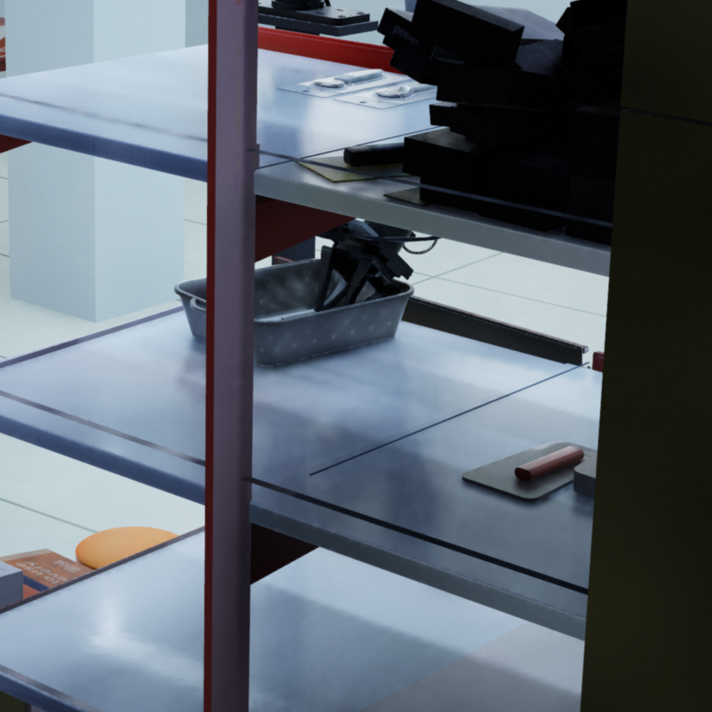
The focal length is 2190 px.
Query: Let me know the depth of pixel x=361, y=232. I need it in m.
Result: 2.67 m
Query: Need the closer of pixel x=332, y=267 and the black box @ x=610, y=4 to the camera.
Result: the black box @ x=610, y=4
Query: Looking at this photo, would you say pixel x=116, y=558 is nearer to the camera than the white handled packaged bottle opener @ x=380, y=97? (yes/no)
Result: no
Query: Report the depth value at pixel x=617, y=699. I need it in m.
Result: 1.11 m
Query: Let me know the depth of pixel x=630, y=379. I need it in m.
Result: 1.06 m
Query: Tell me the distance from the viewpoint to pixel x=627, y=182. I need it in m.
Result: 1.03 m
Query: From the camera, how far is pixel x=646, y=23? I need it in m.
Result: 1.01 m
